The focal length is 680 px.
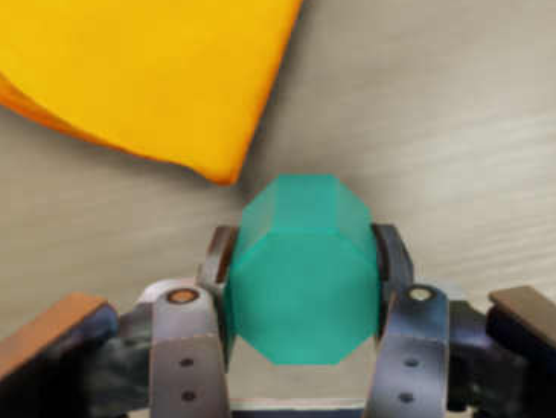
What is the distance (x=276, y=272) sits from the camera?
6.25 inches

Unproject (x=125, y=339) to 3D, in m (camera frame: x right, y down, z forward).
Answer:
(-0.030, 0.026, 0.136)

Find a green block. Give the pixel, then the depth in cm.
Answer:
(302, 263), 15.8 cm

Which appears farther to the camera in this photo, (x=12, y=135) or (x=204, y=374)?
(x=12, y=135)

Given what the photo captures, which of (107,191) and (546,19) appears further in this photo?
(107,191)

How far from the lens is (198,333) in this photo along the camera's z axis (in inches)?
4.98

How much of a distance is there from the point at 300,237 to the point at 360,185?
52 mm

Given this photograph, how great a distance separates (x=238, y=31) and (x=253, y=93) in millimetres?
17

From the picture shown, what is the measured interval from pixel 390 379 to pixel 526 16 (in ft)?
0.397

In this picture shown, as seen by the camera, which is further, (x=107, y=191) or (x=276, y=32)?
(x=107, y=191)

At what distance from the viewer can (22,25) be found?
6.62 inches

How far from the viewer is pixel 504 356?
12.9 centimetres

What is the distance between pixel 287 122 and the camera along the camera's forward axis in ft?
0.642

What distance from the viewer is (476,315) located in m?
0.139

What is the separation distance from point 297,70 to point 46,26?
0.066 meters

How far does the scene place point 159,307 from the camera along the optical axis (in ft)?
0.448

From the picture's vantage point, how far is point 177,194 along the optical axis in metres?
0.206

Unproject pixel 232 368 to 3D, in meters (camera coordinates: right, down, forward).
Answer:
(-0.015, 0.053, 0.228)
